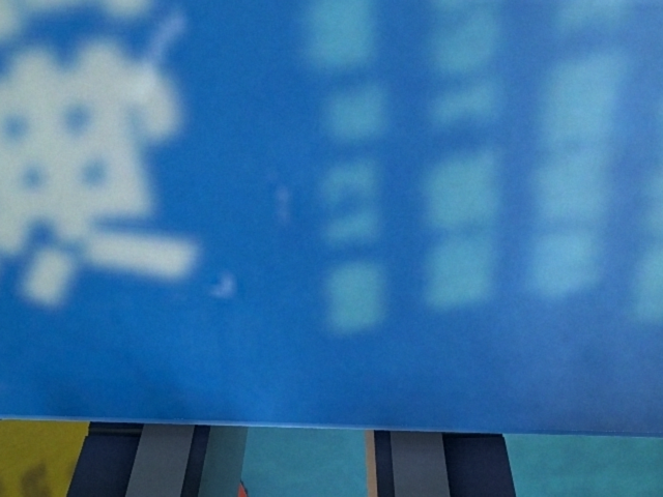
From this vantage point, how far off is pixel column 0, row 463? 23.0 cm
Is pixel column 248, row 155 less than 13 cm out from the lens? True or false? True
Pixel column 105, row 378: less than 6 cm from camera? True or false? False
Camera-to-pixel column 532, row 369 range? 6.9 cm
